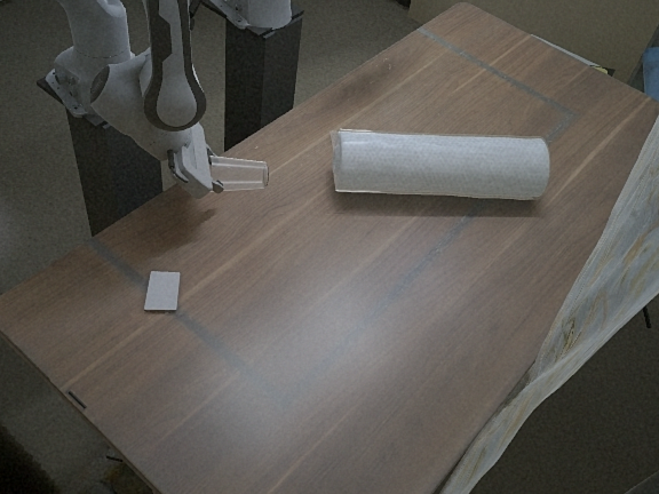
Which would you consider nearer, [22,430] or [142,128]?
[142,128]

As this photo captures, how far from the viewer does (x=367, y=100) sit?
1643 mm

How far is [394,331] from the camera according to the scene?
4.052ft

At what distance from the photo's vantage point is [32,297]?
1.19 metres

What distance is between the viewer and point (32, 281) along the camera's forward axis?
120.7 centimetres

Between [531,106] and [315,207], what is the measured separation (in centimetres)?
64.0

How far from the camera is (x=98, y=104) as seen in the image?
1.17 m

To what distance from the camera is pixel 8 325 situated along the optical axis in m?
1.15

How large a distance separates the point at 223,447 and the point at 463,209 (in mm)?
693

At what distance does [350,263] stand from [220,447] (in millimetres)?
428

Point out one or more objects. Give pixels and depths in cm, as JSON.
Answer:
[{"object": "thin rectangular slab", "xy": [159, 293], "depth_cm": 121.6}, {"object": "clear plastic cup", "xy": [231, 176], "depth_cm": 134.6}, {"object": "white bubble wrap roll", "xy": [531, 157], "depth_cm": 140.6}]

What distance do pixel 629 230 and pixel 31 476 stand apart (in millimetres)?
1666

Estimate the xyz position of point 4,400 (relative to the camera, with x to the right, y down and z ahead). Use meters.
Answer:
(-0.924, 0.437, 1.977)

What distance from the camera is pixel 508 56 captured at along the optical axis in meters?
1.82

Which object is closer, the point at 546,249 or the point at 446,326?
the point at 446,326

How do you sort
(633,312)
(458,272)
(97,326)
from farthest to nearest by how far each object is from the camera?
1. (458,272)
2. (97,326)
3. (633,312)

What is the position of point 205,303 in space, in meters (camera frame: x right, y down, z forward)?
(-0.216, 0.098, 1.223)

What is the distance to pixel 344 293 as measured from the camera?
1.27m
